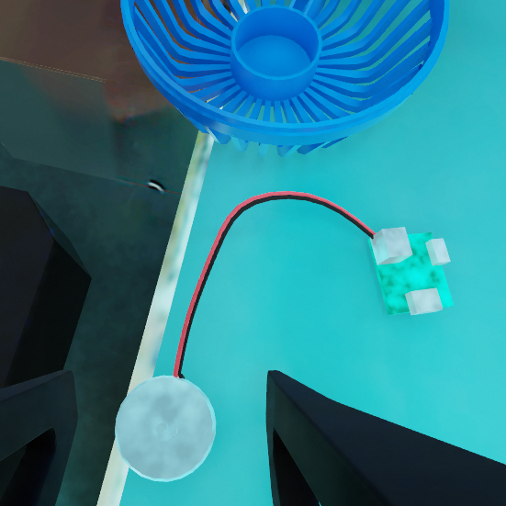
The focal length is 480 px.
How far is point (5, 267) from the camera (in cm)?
65.3
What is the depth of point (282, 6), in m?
0.15
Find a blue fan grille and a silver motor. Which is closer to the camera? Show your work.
Blue fan grille: at (251, 53), depth ≈ 15.7 cm
Silver motor: at (178, 436), depth ≈ 11.3 cm
Compare the depths: 11.3 < 15.7
Closer to the camera: silver motor
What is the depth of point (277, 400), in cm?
9.2
